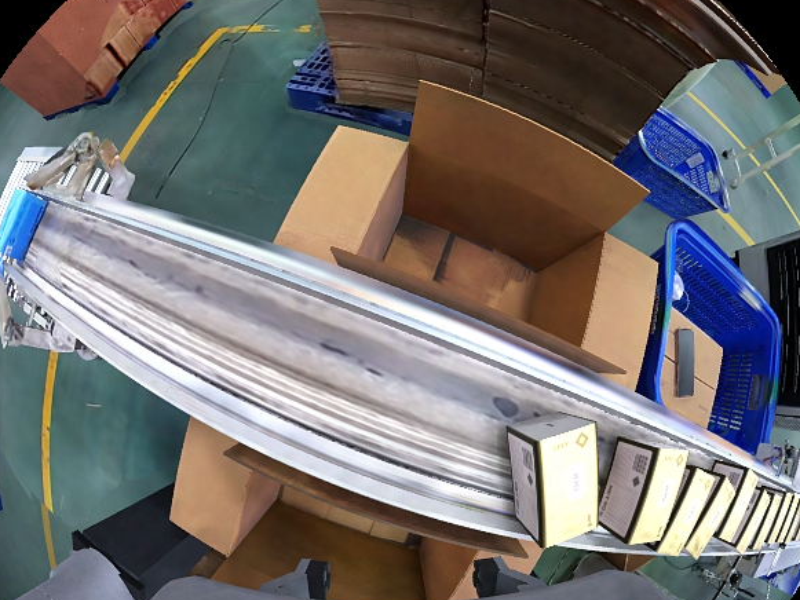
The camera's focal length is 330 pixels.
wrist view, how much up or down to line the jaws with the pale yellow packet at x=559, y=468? Offset is 0.022 metres up.
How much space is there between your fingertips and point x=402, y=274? Something like 0.246 metres.
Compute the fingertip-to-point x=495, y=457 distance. My estimate: 0.217 metres.
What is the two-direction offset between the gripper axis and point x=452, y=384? Slide 0.058 metres to the right and 0.101 metres up.
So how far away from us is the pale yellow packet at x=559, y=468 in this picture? Roughly 0.255 metres.
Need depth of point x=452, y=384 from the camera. Somewhere near 0.338 metres.
